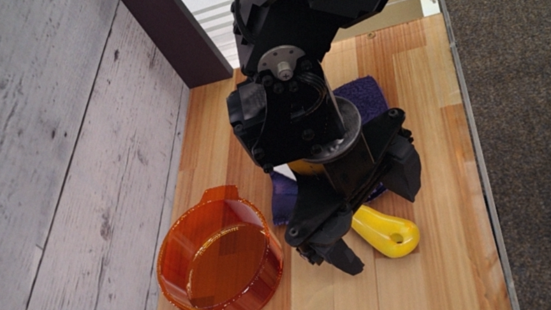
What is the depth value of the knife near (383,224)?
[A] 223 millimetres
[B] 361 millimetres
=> [B]
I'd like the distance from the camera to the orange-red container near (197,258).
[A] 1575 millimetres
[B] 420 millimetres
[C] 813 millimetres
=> [B]
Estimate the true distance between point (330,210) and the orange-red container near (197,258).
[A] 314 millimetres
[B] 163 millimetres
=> [B]
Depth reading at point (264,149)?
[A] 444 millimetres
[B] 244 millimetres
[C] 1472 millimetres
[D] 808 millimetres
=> [B]
